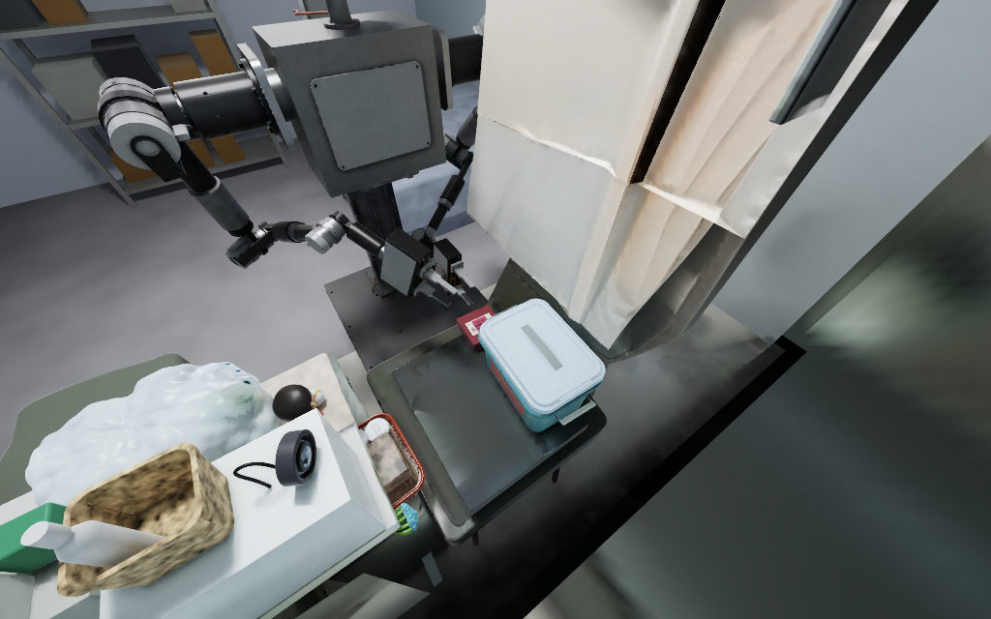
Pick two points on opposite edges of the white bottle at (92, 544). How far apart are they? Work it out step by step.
True span ≈ 3.7 cm
Edge pixels: (90, 565), (95, 520)
Span in pixels = √((95 − 90)² + (565 − 520)²) = 45 px
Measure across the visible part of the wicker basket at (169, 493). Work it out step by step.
True span ≈ 11.2 cm
Edge pixels: (113, 475), (162, 576)
Span in pixels = √((162 − 113)² + (576 − 475)²) = 112 px
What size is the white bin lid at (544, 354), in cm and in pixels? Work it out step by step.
True span ≈ 26.1 cm
Edge pixels: (511, 308), (575, 397)
Span in pixels = √((575 − 511)² + (397 − 308)²) = 110 px
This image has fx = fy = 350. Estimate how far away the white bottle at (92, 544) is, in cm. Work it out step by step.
Depth = focal length × true span / span in pixels = 350 × 3.7 / 45 = 28.8 cm
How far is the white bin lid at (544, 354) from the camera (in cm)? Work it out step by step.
Depth = focal length × true span / span in pixels = 350 × 26.1 / 110 = 83.0 cm
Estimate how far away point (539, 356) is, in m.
0.789
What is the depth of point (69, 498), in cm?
44.3
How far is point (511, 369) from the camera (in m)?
0.769
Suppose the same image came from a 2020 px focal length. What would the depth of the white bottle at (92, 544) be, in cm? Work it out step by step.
Depth = focal length × true span / span in pixels = 2020 × 3.7 / 45 = 166.1 cm
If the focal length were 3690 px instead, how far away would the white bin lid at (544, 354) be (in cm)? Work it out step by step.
Depth = focal length × true span / span in pixels = 3690 × 26.1 / 110 = 875.5 cm
